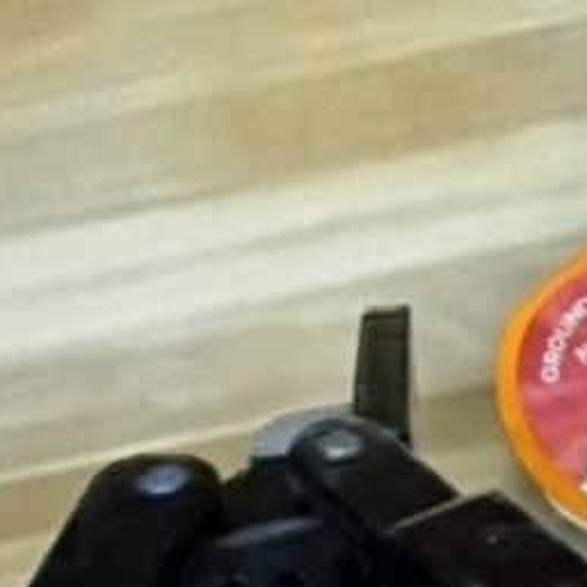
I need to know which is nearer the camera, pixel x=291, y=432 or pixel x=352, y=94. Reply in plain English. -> In the comparison between pixel x=291, y=432 and pixel x=352, y=94, the closer to the camera is pixel x=291, y=432.
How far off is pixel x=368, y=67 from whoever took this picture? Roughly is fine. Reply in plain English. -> Seen from the camera, pixel x=368, y=67 lies at a depth of 10 inches.
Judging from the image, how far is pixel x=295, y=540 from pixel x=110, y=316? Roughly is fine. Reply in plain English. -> The actual distance between pixel x=295, y=540 and pixel x=110, y=316 is close to 5 inches.
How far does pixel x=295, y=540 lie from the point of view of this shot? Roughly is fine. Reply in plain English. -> The camera depth at pixel x=295, y=540 is 5 inches.
